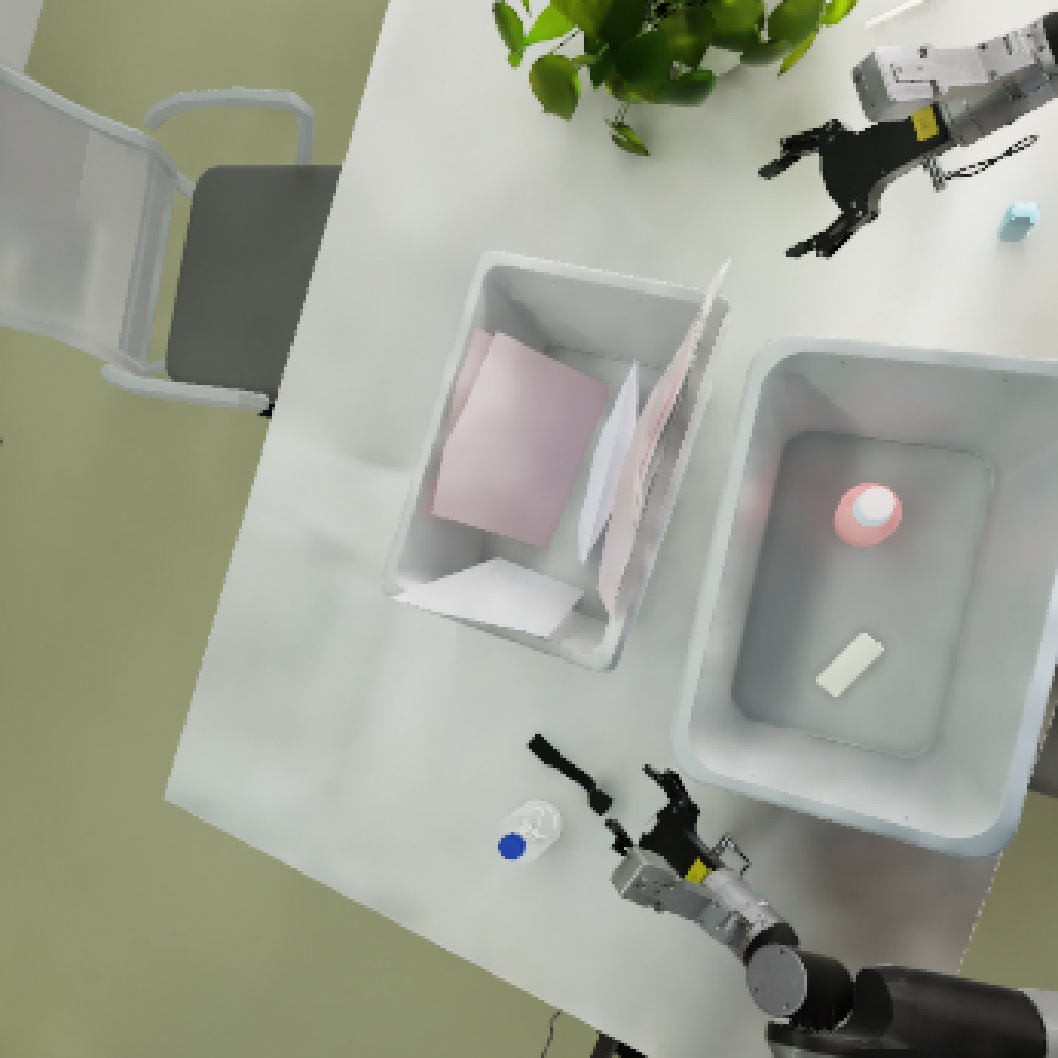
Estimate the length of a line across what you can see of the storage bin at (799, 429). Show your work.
Physical size ≈ 43.7 cm
Opposite edges: (831, 821), (940, 349)
Apparent size = √((940 − 831)² + (821 − 349)²) = 484 px
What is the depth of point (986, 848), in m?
0.756
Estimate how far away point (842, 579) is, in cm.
104.5
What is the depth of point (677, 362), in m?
0.834
